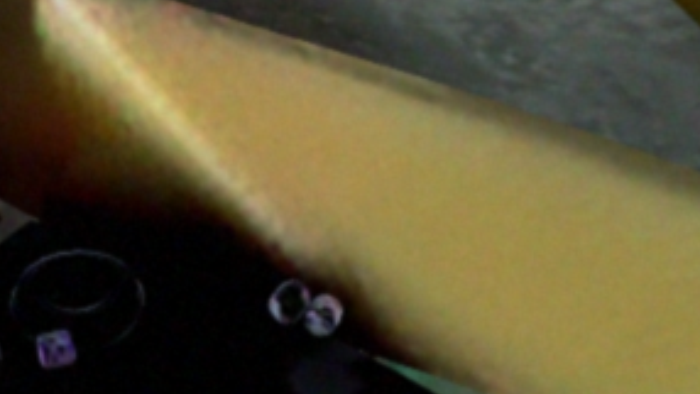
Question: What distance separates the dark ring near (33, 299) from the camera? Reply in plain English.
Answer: Roughly 17.9in from the viewpoint.

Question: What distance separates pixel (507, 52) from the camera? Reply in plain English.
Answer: Roughly 48.4in from the viewpoint.

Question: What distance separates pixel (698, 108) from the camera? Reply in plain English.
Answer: Roughly 47.1in from the viewpoint.

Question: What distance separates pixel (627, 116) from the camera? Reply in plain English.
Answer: Roughly 46.2in from the viewpoint.

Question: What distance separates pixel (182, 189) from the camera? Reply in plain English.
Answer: Roughly 21.2in from the viewpoint.

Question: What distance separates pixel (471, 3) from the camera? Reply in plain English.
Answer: Roughly 50.8in from the viewpoint.

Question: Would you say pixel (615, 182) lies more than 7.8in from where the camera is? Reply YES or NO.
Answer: YES

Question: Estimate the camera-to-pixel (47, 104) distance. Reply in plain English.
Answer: Somewhere near 22.1in.

